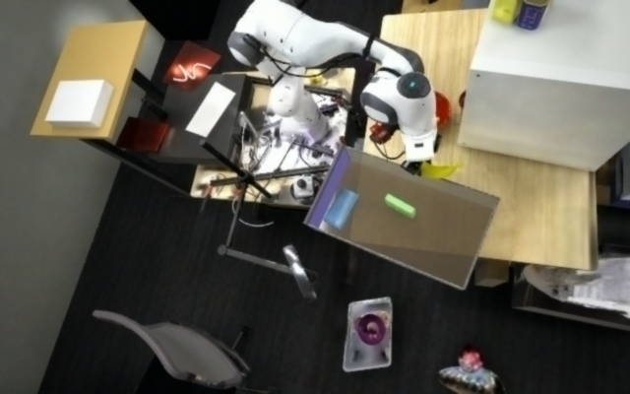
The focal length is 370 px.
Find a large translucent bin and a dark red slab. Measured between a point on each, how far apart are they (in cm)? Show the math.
Large translucent bin: at (412, 242), depth ≈ 117.3 cm
Dark red slab: at (136, 138), depth ≈ 175.6 cm
Gap across the image ≈ 123.1 cm
Depth gap = 175.6 - 117.3 = 58.3 cm
Total distance = sqrt(gap across the image^2 + depth gap^2) = sqrt(123.1^2 + 58.3^2) = 136.2 cm
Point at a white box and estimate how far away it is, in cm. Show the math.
Position in the image: (74, 98)
Edges: (52, 102), (108, 104)
Span in pixels = sqrt((108 - 52)^2 + (104 - 102)^2) = 56 px
True span ≈ 25.7 cm
Distance from the camera = focal length * true span / span in pixels = 370 * 25.7 / 56 = 169.8 cm
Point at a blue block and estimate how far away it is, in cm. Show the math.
Position in the image: (336, 217)
Edges: (332, 225), (351, 191)
Span in pixels = sqrt((351 - 332)^2 + (225 - 191)^2) = 39 px
True span ≈ 13.2 cm
Distance from the camera = focal length * true span / span in pixels = 370 * 13.2 / 39 = 125.2 cm
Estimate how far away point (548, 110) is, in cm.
89.5
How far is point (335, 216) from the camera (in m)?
1.249
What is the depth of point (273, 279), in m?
2.354
